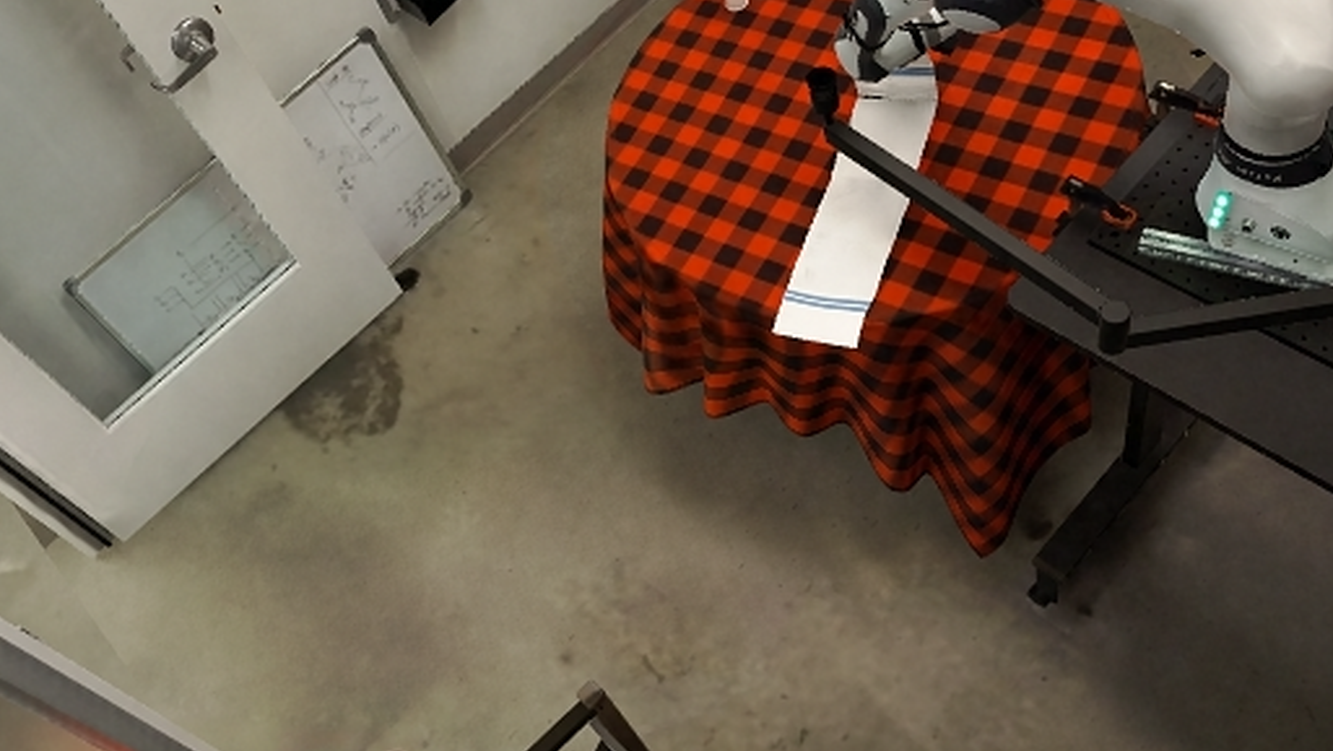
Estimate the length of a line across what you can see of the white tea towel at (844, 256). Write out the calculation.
True span ≈ 13.8 cm
Endpoints: (805, 242), (883, 270)
Apparent span = √((883 - 805)² + (270 - 242)²) = 83 px
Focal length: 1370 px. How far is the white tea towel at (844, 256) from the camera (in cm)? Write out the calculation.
Distance = focal length · true span / apparent span = 1370 · 13.8 / 83 = 227.8 cm
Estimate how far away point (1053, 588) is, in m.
2.497
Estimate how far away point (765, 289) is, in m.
2.258
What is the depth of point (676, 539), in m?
2.879
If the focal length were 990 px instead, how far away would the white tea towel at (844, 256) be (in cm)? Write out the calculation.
Distance = focal length · true span / apparent span = 990 · 13.8 / 83 = 164.6 cm
